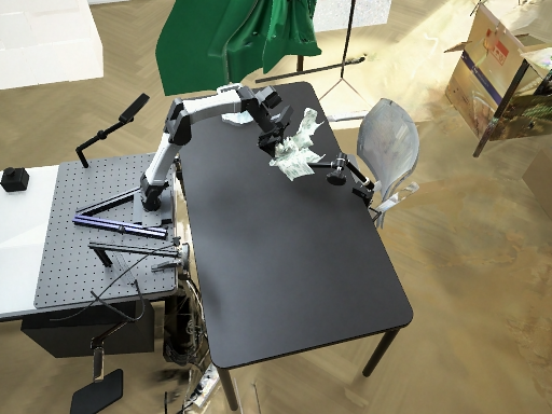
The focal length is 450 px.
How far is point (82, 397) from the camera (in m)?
2.015
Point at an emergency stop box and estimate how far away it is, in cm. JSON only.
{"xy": [19, 181], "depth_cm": 175.9}
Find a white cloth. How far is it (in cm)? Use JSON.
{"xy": [303, 143], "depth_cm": 165.6}
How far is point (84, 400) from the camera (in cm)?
200.7
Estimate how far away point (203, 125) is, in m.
2.037
